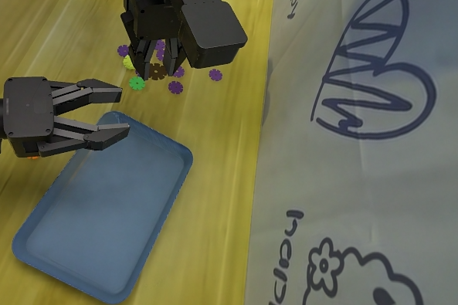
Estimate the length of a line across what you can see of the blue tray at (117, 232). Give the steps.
Real size ≈ 18.5 cm
Opposite edges: (55, 178), (160, 231)
Size in the image = √((160 − 55)² + (231 − 178)²) = 118 px
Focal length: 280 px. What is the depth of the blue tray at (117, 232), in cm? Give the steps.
Distance from the camera = focal length × real size ÷ size in the image = 280 × 18.5 ÷ 118 = 43.9 cm
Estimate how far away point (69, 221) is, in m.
0.44
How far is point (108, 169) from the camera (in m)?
0.49
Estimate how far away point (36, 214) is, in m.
0.41
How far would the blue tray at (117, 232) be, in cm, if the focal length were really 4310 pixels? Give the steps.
Distance from the camera = focal length × real size ÷ size in the image = 4310 × 18.5 ÷ 118 = 675.7 cm
